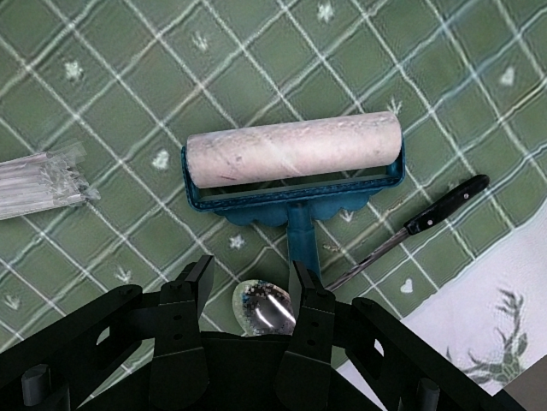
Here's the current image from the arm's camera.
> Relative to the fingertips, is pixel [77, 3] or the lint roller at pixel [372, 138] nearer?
lint roller
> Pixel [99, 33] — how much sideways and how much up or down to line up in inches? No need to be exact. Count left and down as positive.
[+5, -7]
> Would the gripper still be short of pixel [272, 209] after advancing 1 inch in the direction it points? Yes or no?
yes
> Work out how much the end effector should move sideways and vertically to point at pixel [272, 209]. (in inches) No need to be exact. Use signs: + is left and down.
[-1, -1]
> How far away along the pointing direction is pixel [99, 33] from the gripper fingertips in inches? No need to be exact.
3
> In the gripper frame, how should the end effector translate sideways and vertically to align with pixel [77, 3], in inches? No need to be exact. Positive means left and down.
[+5, -8]
